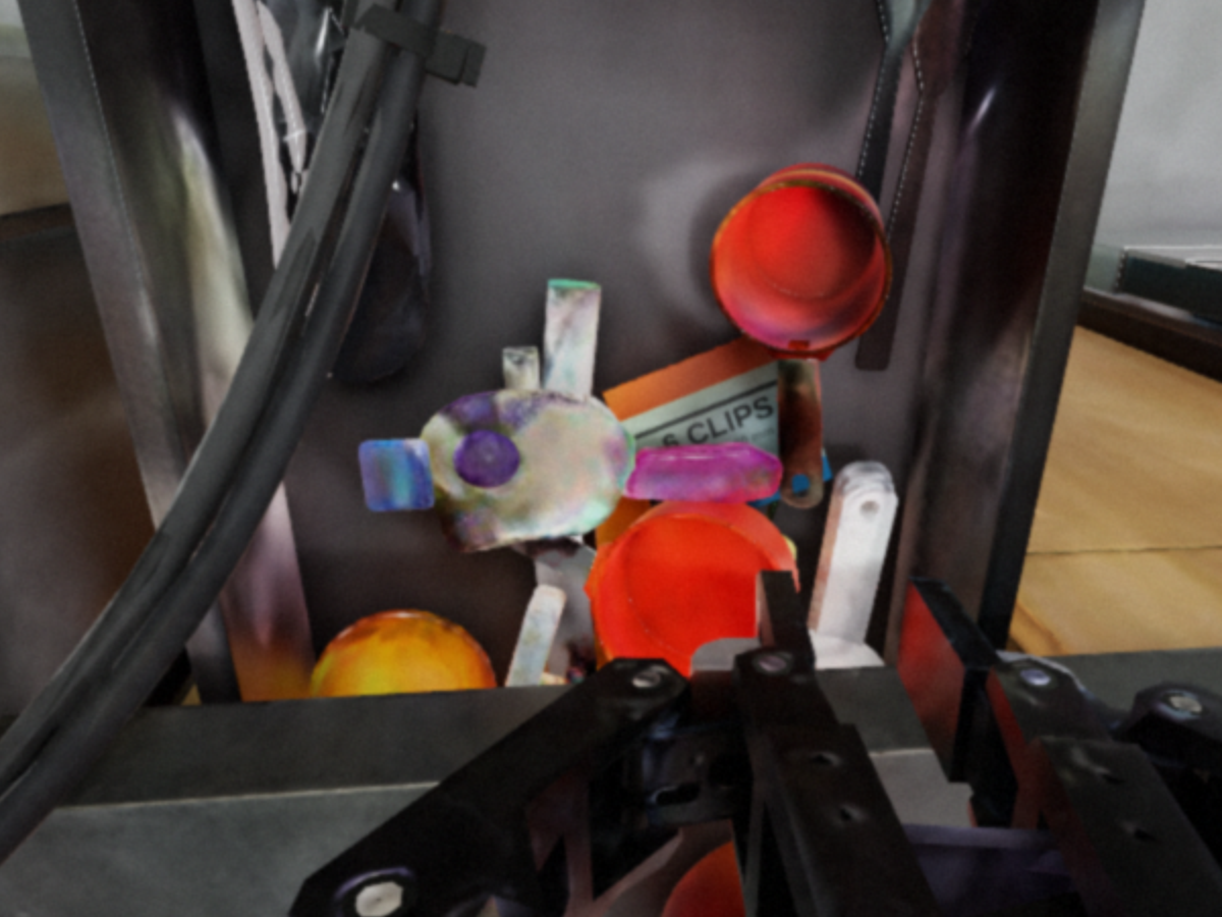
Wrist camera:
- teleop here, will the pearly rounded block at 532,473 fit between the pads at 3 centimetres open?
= Nope
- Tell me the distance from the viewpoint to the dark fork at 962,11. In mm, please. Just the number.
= 278
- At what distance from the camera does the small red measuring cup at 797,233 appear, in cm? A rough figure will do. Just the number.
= 29
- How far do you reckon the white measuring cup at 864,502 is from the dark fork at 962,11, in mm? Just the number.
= 170
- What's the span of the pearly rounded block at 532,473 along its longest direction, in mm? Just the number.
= 89
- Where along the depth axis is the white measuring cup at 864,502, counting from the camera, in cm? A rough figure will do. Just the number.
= 31
